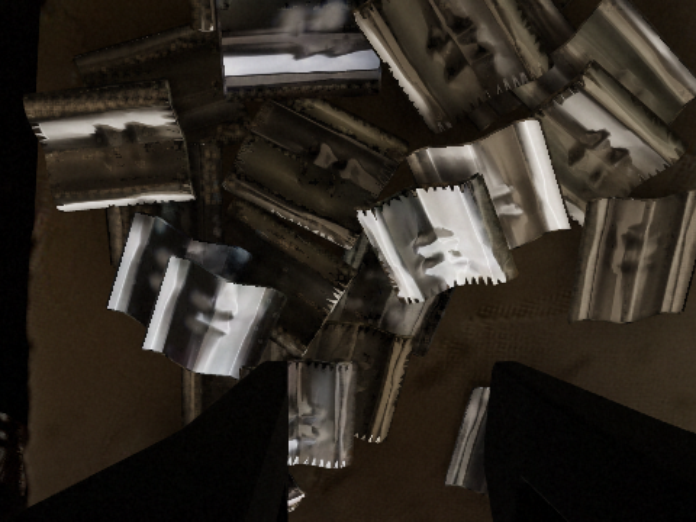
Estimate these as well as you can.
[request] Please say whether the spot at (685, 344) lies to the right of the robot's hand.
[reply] Yes.
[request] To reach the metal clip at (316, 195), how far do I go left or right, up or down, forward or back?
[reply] 8 millimetres left, 22 millimetres up, 12 millimetres forward.
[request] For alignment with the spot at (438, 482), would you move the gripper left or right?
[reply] Right.
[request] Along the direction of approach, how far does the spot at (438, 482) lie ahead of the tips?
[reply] Around 17 millimetres.
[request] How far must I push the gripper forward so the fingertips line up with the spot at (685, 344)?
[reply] Around 13 millimetres.
